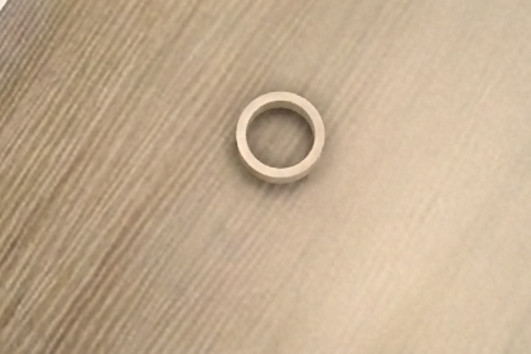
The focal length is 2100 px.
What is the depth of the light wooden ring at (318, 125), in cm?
98.2
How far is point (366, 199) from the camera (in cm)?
97.4
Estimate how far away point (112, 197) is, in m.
0.978
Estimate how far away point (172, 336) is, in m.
0.962
